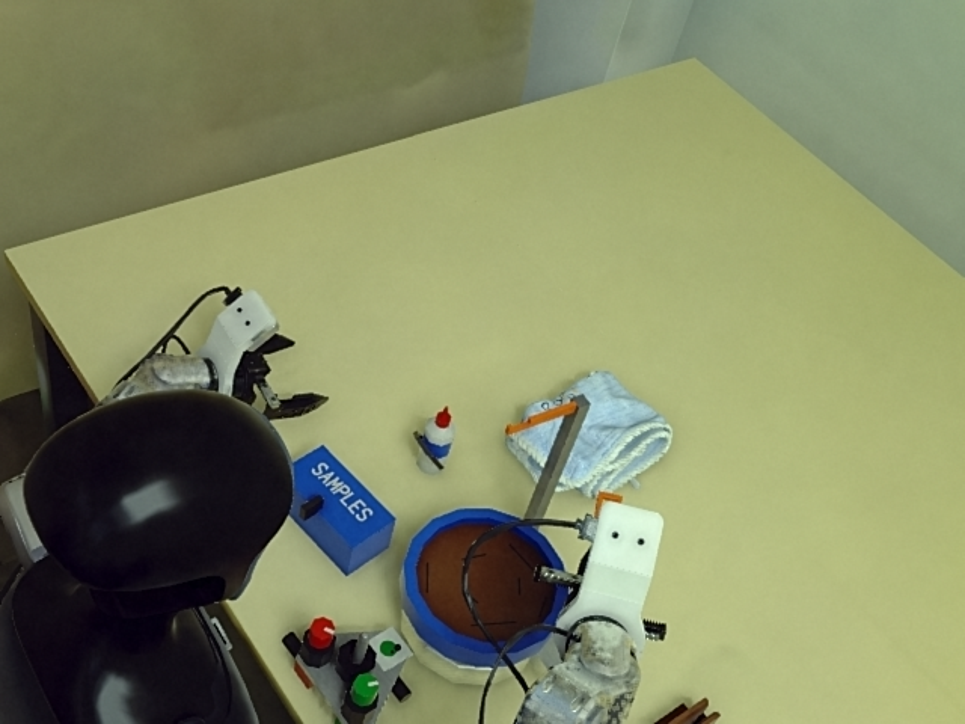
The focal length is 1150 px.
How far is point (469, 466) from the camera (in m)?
1.286
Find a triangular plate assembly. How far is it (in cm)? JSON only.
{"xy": [347, 706], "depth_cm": 100.0}
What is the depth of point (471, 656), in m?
1.049
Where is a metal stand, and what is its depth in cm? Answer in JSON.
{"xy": [536, 509], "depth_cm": 117.2}
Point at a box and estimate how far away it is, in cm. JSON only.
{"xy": [362, 522], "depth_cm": 114.3}
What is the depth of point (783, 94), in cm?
235.8
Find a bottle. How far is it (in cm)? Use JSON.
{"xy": [439, 442], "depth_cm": 122.5}
